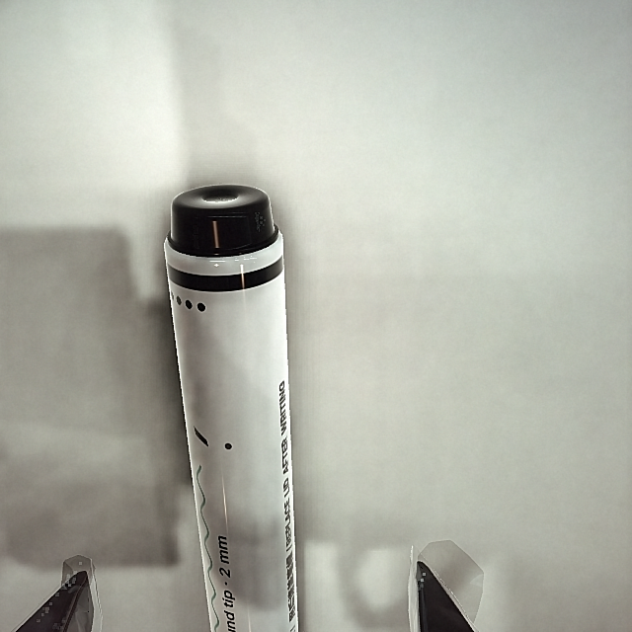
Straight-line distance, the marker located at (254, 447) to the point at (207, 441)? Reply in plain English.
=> Somewhere around 0.7 cm.
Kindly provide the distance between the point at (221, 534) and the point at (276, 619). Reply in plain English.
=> Roughly 2.0 cm in a straight line.
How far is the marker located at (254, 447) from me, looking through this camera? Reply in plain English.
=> The marker located at (254, 447) sits about 10.4 cm away.
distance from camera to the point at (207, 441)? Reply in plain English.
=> The point at (207, 441) sits about 10.4 cm away.
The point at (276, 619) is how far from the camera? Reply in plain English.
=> About 12.0 cm from the camera.
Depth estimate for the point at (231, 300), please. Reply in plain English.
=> Estimated at 9.3 cm.
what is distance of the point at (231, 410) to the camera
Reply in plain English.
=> About 10.0 cm from the camera.
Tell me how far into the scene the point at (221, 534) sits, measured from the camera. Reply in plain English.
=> Maybe 11.1 cm.
